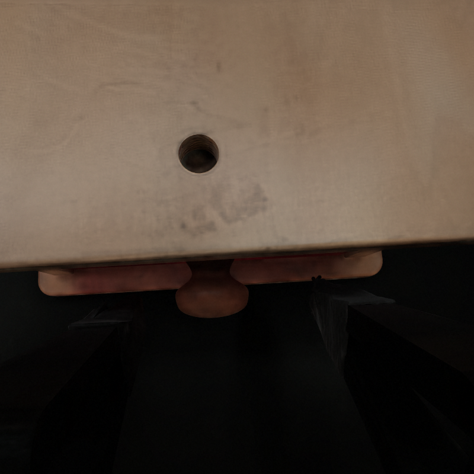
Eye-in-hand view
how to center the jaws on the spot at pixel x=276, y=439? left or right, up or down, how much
Right: 2.4 centimetres, then down: 8.1 centimetres.
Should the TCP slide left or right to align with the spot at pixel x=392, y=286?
Right.
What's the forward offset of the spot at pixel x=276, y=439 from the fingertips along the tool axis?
0.8 centimetres.
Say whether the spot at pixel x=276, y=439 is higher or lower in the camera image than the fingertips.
Lower.
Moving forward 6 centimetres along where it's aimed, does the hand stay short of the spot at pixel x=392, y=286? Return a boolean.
False
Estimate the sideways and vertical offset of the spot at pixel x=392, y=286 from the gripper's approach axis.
Right: 7.9 centimetres, then down: 3.0 centimetres.
